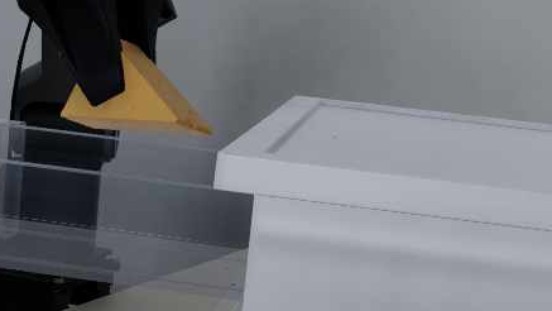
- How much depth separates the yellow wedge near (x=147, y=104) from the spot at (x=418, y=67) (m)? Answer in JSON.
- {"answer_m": 0.87}
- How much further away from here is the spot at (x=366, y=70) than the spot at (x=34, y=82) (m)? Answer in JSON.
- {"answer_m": 0.40}
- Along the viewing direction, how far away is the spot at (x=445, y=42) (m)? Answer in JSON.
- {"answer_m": 1.52}
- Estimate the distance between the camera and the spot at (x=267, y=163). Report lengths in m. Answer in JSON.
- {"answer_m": 0.62}
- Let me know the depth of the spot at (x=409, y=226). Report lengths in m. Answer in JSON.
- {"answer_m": 0.61}
